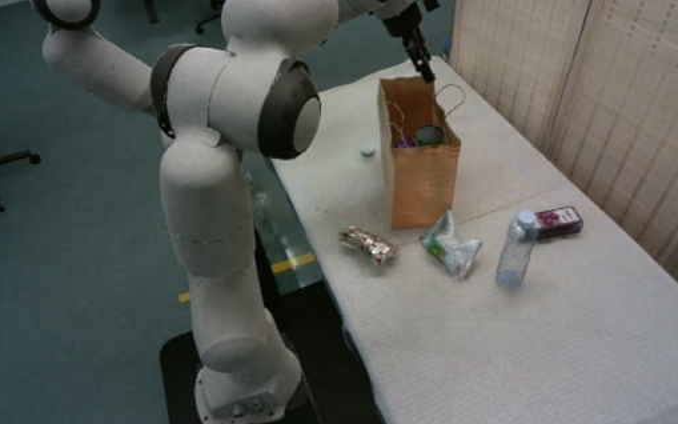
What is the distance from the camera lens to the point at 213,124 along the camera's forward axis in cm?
56.5

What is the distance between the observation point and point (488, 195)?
1.318 metres

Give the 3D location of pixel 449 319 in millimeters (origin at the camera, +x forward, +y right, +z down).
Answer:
(1088, 249, 241)

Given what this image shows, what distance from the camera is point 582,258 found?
3.804 ft

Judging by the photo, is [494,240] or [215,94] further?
[494,240]

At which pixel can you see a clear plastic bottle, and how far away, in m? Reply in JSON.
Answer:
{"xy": [516, 248], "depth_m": 1.010}

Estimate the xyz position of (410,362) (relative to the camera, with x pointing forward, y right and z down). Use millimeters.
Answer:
(1031, 153, 320)

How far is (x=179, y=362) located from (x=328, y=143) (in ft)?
3.051

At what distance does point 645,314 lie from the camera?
1.051m

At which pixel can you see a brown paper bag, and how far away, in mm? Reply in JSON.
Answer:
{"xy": [400, 104], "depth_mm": 1299}

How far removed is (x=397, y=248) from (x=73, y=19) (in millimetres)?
807

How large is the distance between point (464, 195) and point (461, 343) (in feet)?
1.437

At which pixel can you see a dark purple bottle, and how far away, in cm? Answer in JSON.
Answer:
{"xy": [550, 226], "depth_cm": 117.5}

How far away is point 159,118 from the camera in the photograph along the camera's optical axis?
0.585 m

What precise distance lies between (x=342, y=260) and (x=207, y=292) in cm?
54.1

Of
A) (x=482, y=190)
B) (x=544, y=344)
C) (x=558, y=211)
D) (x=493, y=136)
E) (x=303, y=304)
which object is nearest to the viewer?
(x=544, y=344)

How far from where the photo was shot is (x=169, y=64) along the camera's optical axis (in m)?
0.571

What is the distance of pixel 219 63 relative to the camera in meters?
0.560

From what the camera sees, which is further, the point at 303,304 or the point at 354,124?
the point at 303,304

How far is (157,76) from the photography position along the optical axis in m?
0.577
